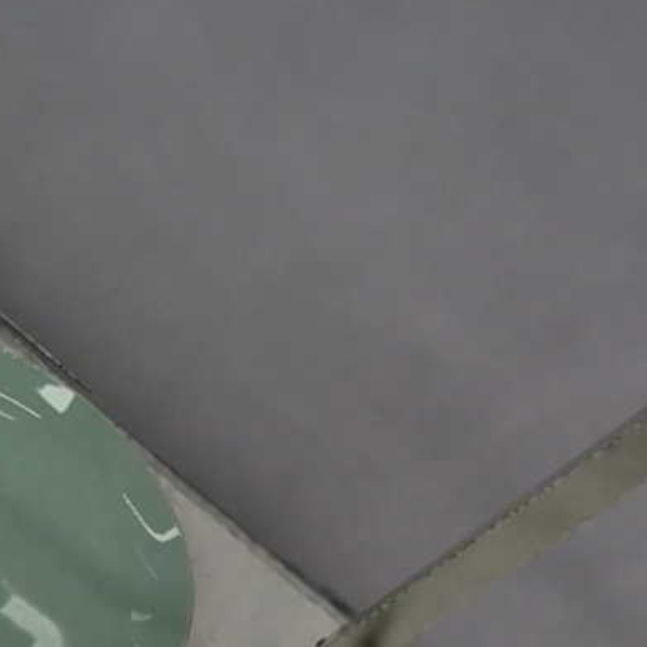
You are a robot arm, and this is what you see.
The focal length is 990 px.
Please compare the spot at pixel 468,572 and the spot at pixel 398,15 and say which is nearer to the camera.
Answer:
That would be the spot at pixel 468,572.
depth from camera for the spot at pixel 74,192
Answer:
52.5 centimetres.
How long would a straight line from the spot at pixel 468,572 to the spot at pixel 454,248 be?
Answer:
About 17.0 centimetres, straight-line.
What's the depth of the spot at pixel 243,288 in this frame?
Answer:
The camera is 52.1 centimetres from the spot at pixel 243,288.
